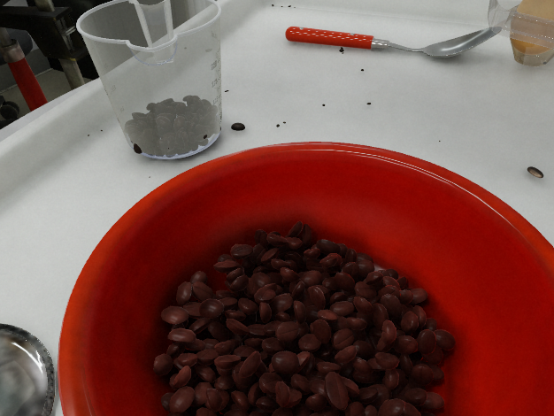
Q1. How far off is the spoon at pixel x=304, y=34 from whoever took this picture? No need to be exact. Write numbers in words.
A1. Seventeen inches

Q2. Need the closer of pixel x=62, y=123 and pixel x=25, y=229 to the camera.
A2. Pixel x=25, y=229

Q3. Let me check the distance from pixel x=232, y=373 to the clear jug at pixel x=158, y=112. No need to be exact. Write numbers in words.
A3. Six inches

